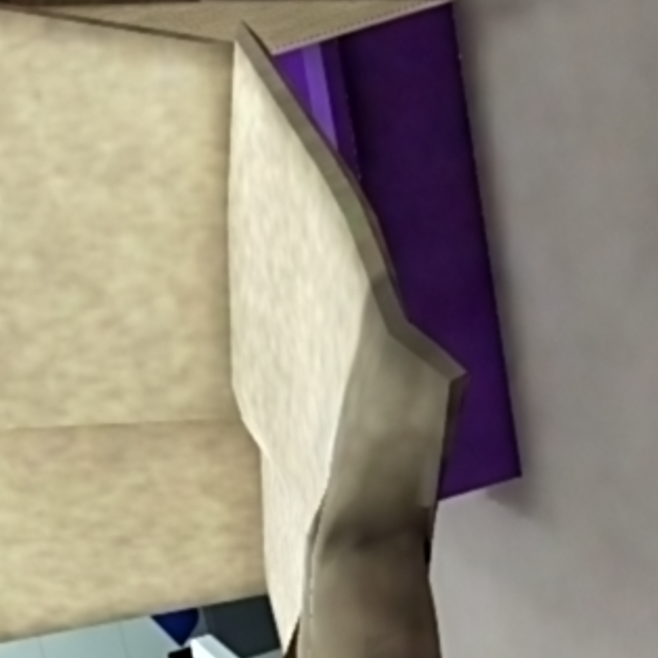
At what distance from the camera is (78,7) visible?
34.1 centimetres

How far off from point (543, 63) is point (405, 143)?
8.5cm

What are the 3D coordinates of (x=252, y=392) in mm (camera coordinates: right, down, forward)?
(-11, 9, 230)

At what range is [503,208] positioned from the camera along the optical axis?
677 millimetres

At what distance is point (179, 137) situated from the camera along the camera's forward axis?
0.244m

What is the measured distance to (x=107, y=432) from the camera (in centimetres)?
25.4

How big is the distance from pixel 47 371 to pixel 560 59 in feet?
1.281

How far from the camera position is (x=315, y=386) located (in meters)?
0.195

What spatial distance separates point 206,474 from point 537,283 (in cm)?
42.4

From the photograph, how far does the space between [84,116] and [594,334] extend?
407 mm

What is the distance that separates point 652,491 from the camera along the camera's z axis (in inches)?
24.03

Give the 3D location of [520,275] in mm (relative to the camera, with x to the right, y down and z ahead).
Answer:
(83, -23, 677)

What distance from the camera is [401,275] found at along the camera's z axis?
0.687 m

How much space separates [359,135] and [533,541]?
0.209m

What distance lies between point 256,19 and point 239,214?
0.702 ft

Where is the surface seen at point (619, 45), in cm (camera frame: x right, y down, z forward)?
(10.3, -10.0, 55.9)

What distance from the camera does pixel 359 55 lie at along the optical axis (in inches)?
26.21

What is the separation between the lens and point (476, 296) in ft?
2.301
